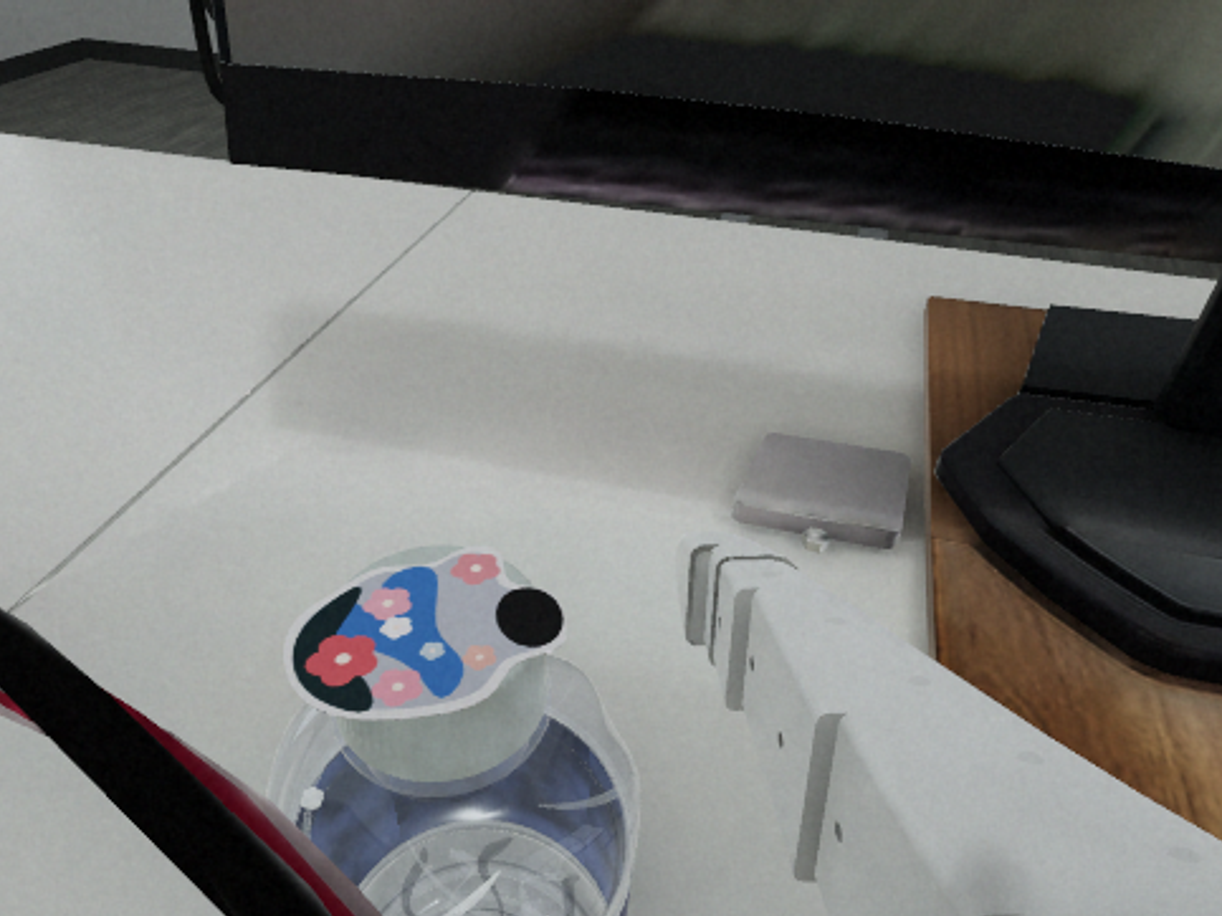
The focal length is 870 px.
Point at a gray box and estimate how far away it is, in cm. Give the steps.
Position in the image: (864, 514)
Edge pixels: (743, 475), (905, 502)
Size in pixels = sqrt((905 - 743)**2 + (502 - 475)**2) = 164 px
Physical size ~ 5.6 cm
Depth = focal length * physical size / size in pixels = 870 * 5.6 / 164 = 29.7 cm
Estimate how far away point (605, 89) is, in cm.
24.6
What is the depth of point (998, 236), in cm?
23.4
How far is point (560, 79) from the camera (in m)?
0.248
